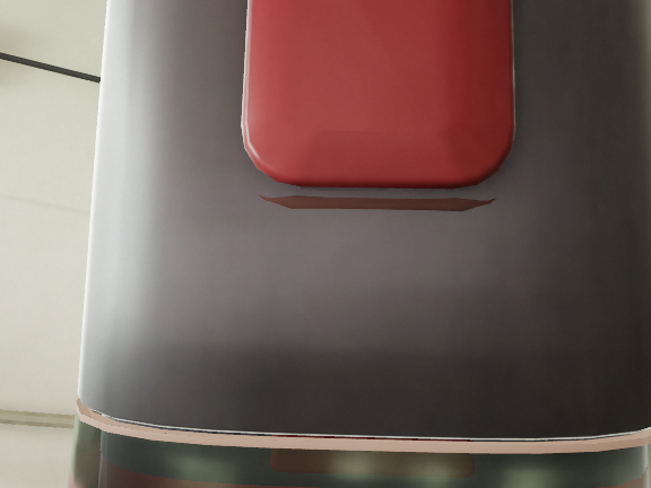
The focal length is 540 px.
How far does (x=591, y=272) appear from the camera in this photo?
0.061 m

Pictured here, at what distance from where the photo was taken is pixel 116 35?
0.076m

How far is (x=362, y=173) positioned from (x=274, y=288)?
16mm

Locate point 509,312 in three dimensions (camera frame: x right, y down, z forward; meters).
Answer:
(0.021, 0.008, 0.059)

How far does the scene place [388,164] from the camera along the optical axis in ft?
0.199

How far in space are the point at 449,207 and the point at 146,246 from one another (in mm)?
36

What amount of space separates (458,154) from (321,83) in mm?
18

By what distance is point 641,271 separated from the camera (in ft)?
0.208

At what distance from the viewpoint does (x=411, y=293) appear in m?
0.060

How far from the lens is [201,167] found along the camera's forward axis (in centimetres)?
6.5

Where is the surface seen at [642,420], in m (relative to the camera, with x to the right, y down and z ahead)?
(0.036, 0.020, 0.060)

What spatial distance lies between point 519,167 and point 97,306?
0.180ft

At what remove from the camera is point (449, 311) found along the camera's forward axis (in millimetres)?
60

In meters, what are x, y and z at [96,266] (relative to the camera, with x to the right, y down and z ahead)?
(-0.030, 0.003, 0.072)

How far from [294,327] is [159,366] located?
1.6 centimetres

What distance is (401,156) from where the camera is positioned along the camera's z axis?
0.061m

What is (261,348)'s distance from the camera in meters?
0.061
